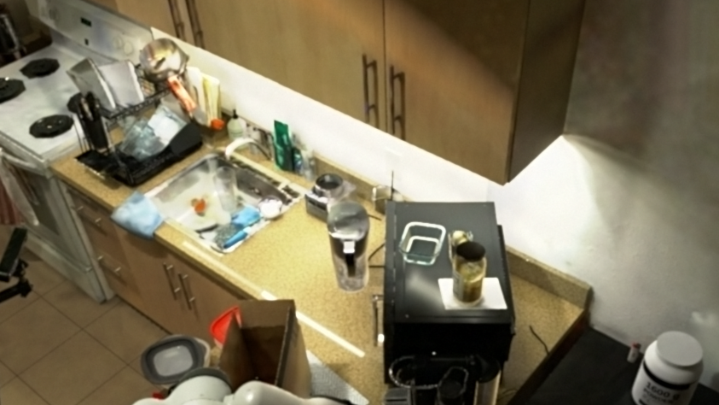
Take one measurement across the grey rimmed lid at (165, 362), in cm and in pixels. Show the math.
Actual size: about 18.2 cm
Endpoints: (141, 370), (202, 350)
Size in pixels = sqrt((202 - 141)^2 + (370 - 350)^2) = 64 px
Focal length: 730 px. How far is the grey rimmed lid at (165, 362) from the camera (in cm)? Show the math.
Distance = focal length * actual size / size in pixels = 730 * 18.2 / 64 = 207.6 cm
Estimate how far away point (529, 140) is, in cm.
188.6
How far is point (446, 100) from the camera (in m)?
1.850
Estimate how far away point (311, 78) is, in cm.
213.9
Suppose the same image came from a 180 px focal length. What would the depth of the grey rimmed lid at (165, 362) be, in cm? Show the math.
Distance = focal length * actual size / size in pixels = 180 * 18.2 / 64 = 51.2 cm
